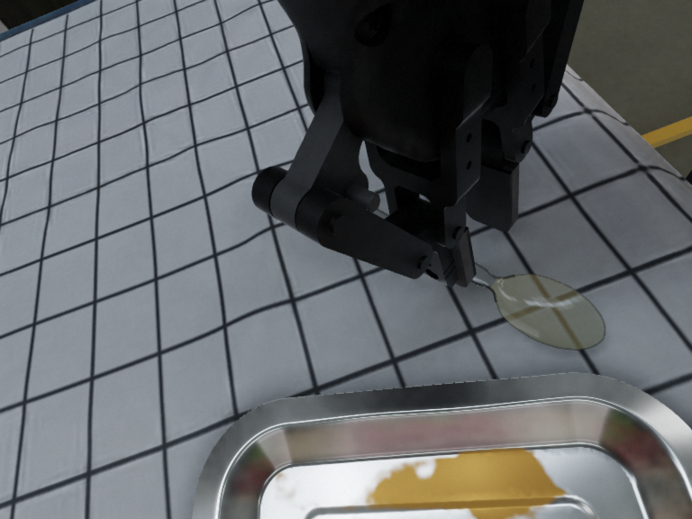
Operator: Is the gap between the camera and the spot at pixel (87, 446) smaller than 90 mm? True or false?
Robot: false
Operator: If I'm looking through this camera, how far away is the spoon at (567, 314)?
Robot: 188 mm
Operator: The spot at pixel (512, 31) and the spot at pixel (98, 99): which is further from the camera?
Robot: the spot at pixel (98, 99)
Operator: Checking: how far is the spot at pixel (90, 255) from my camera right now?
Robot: 271 mm
